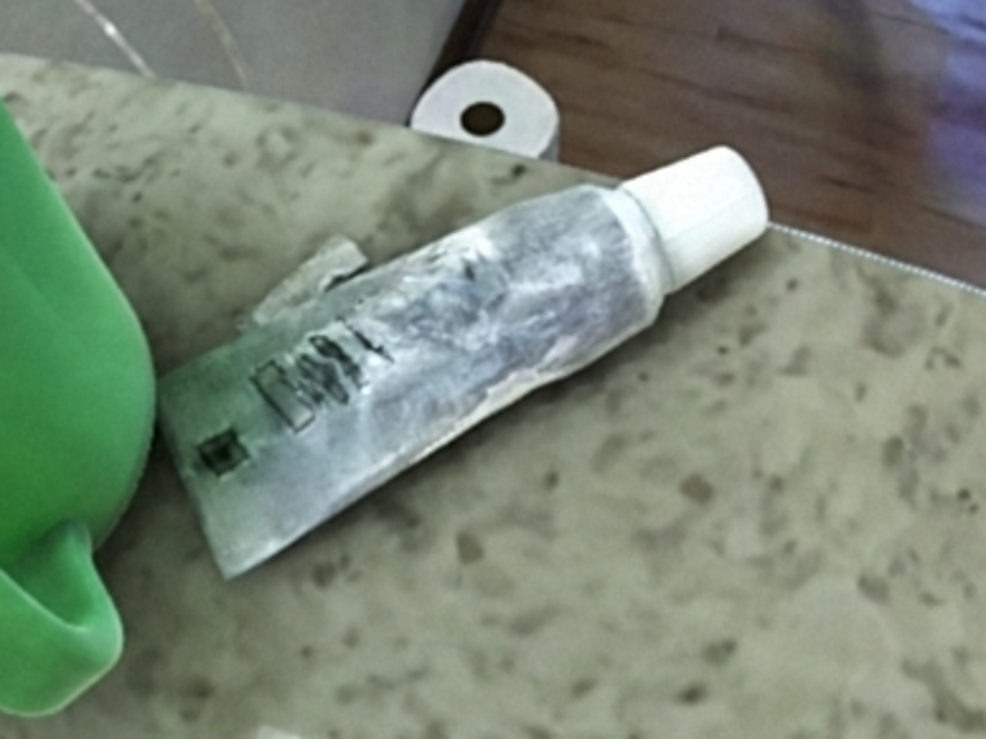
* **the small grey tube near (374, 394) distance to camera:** 0.141 meters.
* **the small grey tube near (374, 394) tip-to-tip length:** 0.083 meters.
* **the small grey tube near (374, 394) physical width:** 0.030 meters.
